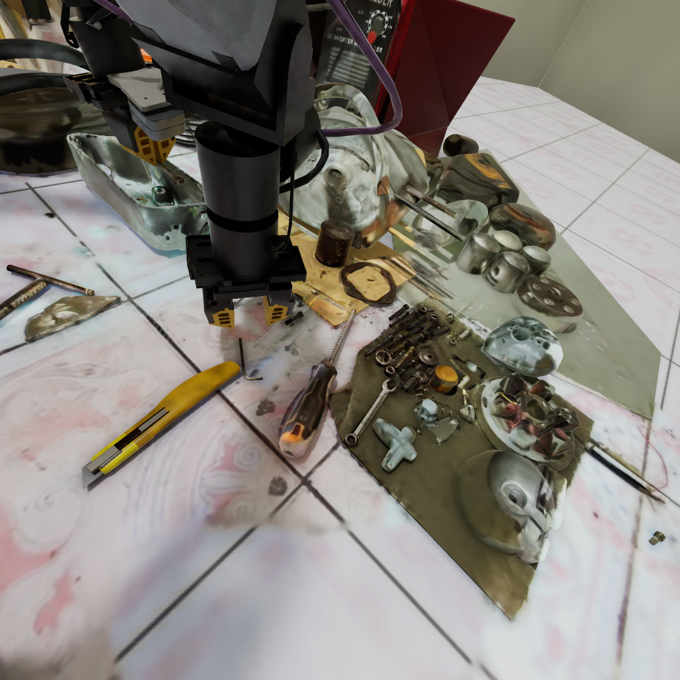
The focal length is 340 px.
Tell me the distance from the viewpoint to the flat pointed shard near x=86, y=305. 39 centimeters.
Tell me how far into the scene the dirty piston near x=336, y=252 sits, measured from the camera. 51 centimeters.
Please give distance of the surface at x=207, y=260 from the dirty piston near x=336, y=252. 24 centimeters.
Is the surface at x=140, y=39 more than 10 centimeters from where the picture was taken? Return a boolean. True
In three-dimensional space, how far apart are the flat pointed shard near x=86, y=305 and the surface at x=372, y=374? 34 centimeters.
